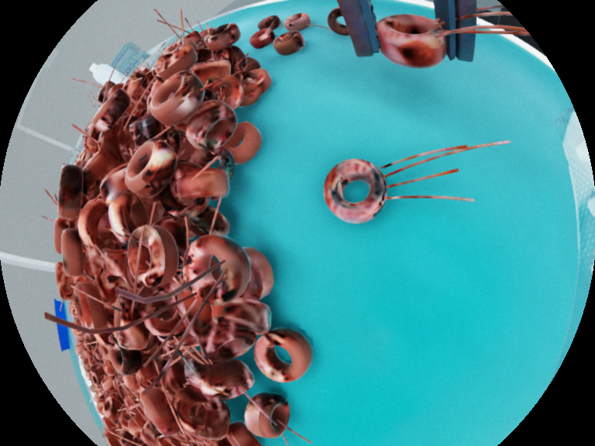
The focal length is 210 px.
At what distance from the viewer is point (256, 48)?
15.3cm

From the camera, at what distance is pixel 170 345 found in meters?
0.071

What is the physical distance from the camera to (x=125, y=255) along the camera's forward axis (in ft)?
0.243

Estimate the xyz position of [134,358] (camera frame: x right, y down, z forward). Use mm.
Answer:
(-88, 74, 69)

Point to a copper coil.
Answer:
(428, 51)

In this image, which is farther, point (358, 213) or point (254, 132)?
point (254, 132)

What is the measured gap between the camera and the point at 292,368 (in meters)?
0.072

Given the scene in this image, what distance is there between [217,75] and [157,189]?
2.95 inches

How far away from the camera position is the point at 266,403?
0.225 feet

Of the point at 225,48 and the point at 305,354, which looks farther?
the point at 225,48

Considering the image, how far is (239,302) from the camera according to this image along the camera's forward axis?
0.075m

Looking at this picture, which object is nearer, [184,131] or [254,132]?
[184,131]

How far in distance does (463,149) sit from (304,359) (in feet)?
0.320

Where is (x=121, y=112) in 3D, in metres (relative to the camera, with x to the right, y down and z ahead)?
(-0.091, -0.057, 0.068)

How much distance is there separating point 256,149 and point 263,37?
13.7 cm

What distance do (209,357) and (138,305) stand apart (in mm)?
37

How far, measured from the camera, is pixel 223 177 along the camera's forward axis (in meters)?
0.089

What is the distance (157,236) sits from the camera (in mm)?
67
